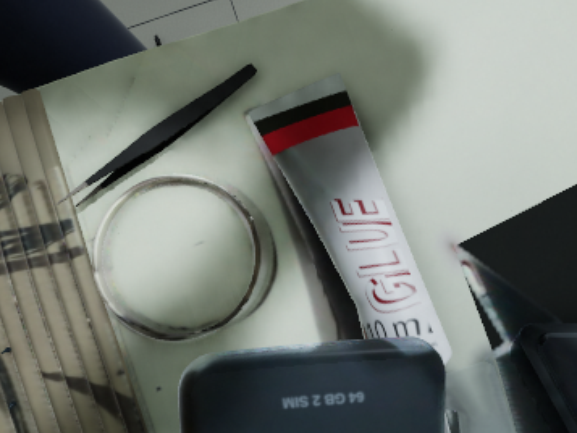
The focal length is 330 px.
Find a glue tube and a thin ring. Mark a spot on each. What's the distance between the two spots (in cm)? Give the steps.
Glue tube: pixel (364, 244), depth ≈ 14.2 cm
Thin ring: pixel (126, 317), depth ≈ 16.5 cm
Offset across the image ≈ 12.4 cm
Depth offset = 16.5 - 14.2 = 2.3 cm
Straight-line distance = sqrt(offset across the image^2 + depth offset^2) = sqrt(12.4^2 + 2.3^2) = 12.6 cm
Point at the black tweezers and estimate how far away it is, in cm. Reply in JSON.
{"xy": [126, 163], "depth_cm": 17.1}
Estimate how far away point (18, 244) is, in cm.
16.9
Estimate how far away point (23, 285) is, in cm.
16.7
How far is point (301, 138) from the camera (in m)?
0.163
